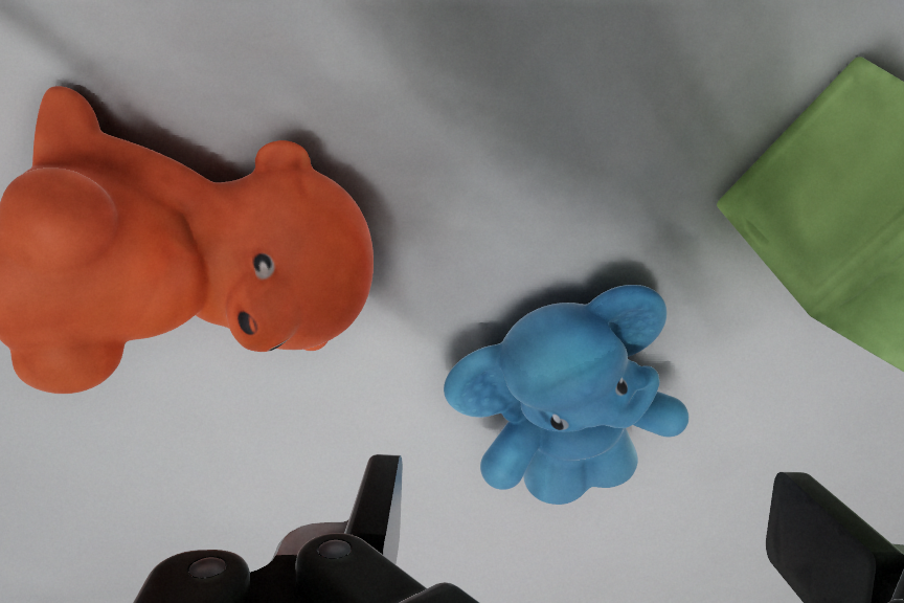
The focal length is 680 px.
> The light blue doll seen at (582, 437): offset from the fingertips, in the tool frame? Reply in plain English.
The hand-frame displacement from the fingertips to the light blue doll seen at (582, 437) is 1.4 centimeters right, 1.5 centimeters down and 6.2 centimeters forward.
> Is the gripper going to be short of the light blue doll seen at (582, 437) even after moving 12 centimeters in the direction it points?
no
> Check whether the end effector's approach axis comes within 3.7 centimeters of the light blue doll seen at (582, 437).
yes
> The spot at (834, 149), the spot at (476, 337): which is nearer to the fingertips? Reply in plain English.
From the fingertips, the nearer of the spot at (834, 149) and the spot at (476, 337) is the spot at (476, 337).
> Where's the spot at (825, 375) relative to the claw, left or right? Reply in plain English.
Horizontally, the spot at (825, 375) is offset from the gripper to the right.
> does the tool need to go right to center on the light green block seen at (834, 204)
yes
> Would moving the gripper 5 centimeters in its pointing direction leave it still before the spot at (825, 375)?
yes
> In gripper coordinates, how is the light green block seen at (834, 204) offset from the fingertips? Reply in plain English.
In the end effector's own frame, reaching the light green block seen at (834, 204) takes a move of 6.9 centimeters right, 6.5 centimeters up and 2.1 centimeters forward.
